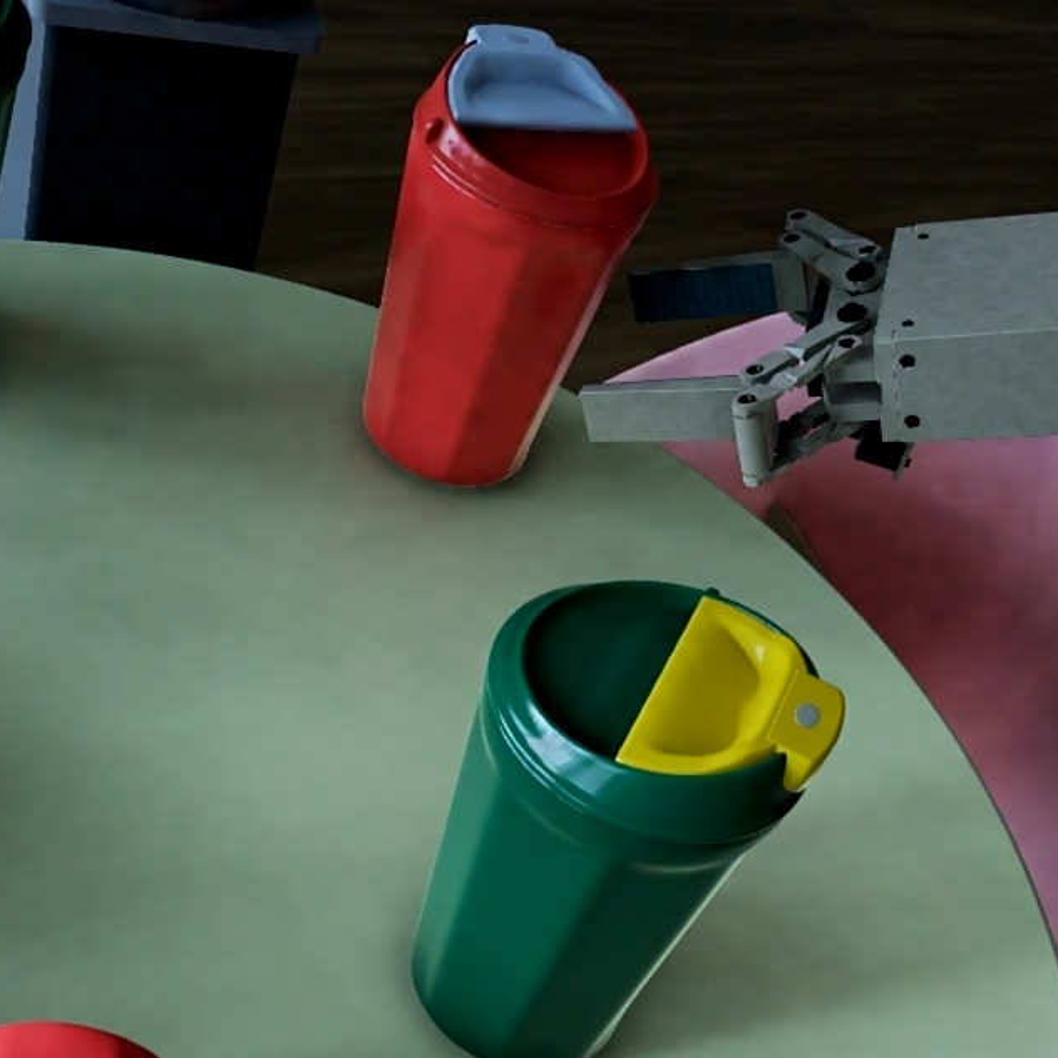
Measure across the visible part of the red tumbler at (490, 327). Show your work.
Physical size ≈ 7.3 cm
Edges: (383, 290), (573, 356)
Apparent size = sqrt((573 - 383)^2 + (356 - 290)^2) = 201 px
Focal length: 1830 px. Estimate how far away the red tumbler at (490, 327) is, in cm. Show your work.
Distance from the camera = focal length * physical size / apparent size = 1830 * 7.3 / 201 = 66.5 cm
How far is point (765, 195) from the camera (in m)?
2.367
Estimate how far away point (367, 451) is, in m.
0.702
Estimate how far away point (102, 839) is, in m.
0.548
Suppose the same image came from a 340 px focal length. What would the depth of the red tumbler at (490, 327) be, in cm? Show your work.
Distance from the camera = focal length * physical size / apparent size = 340 * 7.3 / 201 = 12.3 cm
